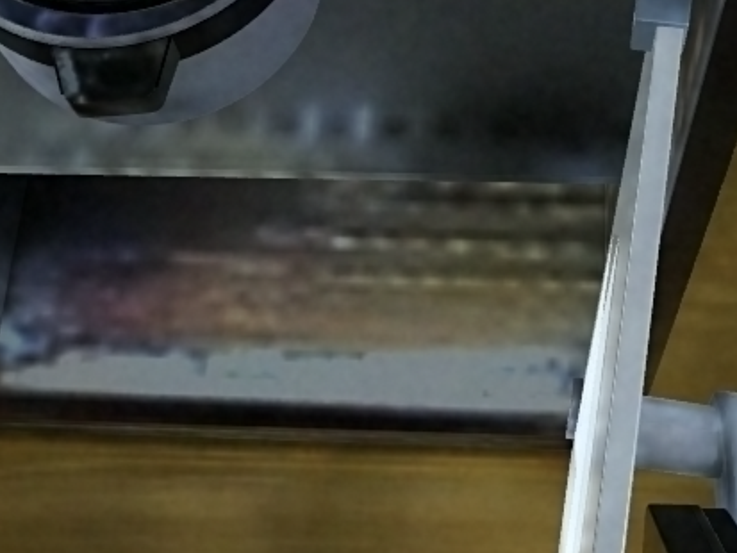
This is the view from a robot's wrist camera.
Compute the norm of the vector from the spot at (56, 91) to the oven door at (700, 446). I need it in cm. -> The distance is about 26.3 centimetres.
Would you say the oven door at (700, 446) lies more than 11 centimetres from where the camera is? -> yep
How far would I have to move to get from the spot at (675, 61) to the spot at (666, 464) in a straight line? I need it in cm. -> Approximately 8.0 centimetres.
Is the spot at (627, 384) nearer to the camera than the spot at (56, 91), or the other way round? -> The spot at (627, 384), it seems.
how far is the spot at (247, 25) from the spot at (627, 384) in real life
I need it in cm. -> Close to 21.4 centimetres.
